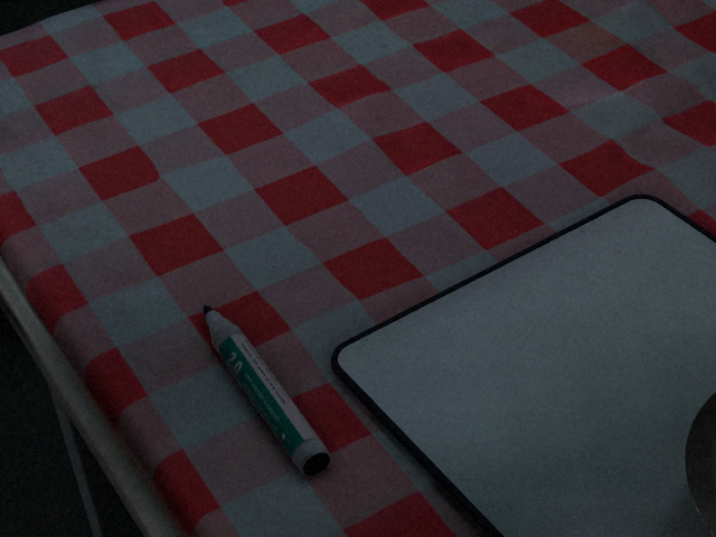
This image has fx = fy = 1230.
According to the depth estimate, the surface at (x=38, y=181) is 0.757 m from the camera.
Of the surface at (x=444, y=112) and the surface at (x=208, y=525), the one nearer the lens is the surface at (x=208, y=525).
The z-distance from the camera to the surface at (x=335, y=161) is 0.758 m.
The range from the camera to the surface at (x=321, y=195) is 0.735 m.
